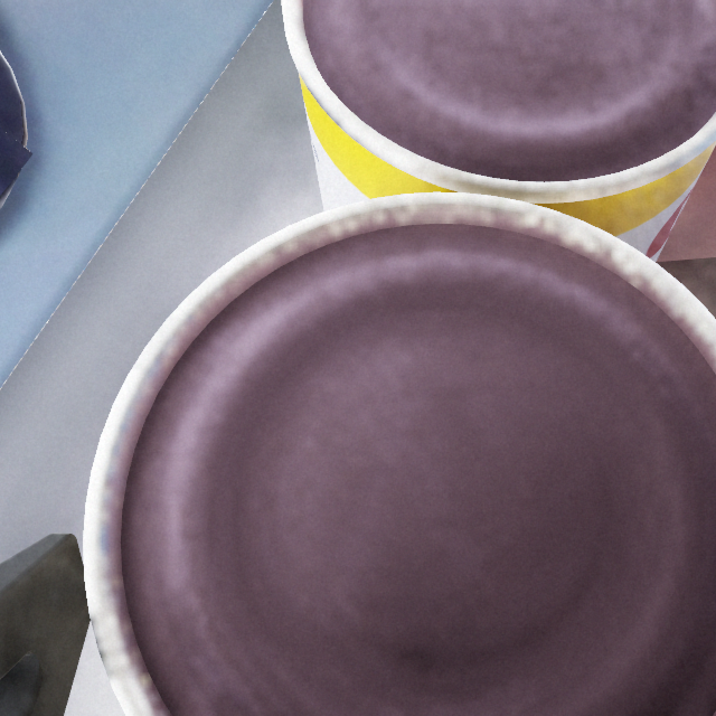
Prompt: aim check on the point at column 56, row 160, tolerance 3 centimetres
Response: no

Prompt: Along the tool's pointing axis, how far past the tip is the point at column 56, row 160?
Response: About 0.066 metres.

